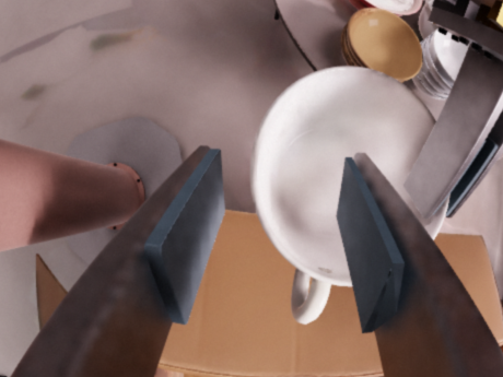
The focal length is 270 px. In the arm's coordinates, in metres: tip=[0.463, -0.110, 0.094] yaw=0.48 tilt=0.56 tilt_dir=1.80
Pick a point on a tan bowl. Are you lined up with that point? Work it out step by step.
Tan bowl: pixel (374, 36)
Going straight down, the gripper lands at: (265, 189)
Gap right in the picture ≈ 0.184 m
Gap up in the picture ≈ 0.264 m
Picture right, in the arm's axes = (cos(yaw), sin(yaw)) = (cos(0.48), sin(0.48)) = (0.887, 0.462)
Picture up, in the arm's axes = (-sin(yaw), cos(yaw)) = (-0.462, 0.887)
Move = gap right × picture right + gap up × picture up = 0.184 × (0.887, 0.462) + 0.264 × (-0.462, 0.887) = (0.041, 0.319) m
Goal = tip + move = (0.463, -0.110) + (0.041, 0.319) = (0.504, 0.209) m
Length of the move = √(0.041² + 0.319²) = 0.322 m
Lined up (within 0.02 m)? 0.322 ≥ 0.02, so no
